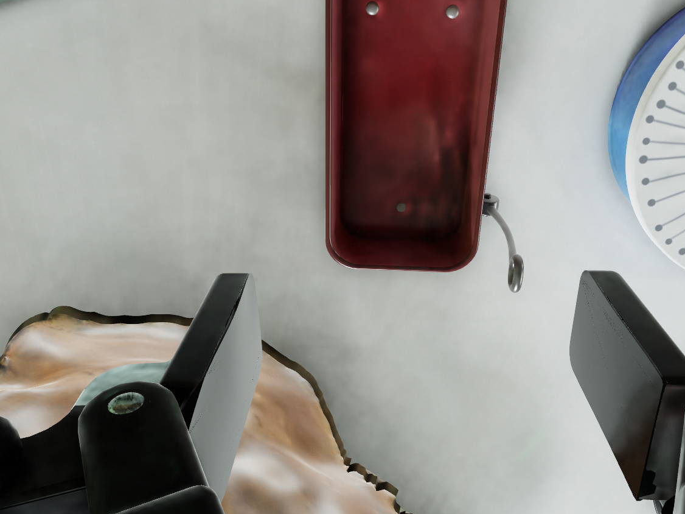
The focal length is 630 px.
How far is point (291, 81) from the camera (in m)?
0.22
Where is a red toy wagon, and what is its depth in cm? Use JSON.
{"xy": [382, 184], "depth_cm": 21.3}
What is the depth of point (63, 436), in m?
0.08
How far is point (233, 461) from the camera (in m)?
0.10
